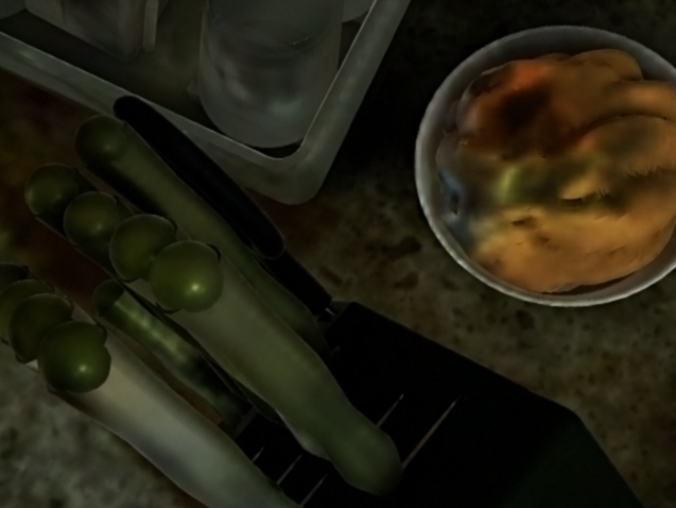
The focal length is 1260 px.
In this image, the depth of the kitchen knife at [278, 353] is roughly 13.5 inches.
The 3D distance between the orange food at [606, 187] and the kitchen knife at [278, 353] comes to 10.6 inches.
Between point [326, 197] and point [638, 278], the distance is 6.8 inches.
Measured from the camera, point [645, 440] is 24.2 inches away.
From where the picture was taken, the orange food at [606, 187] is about 22.4 inches away.
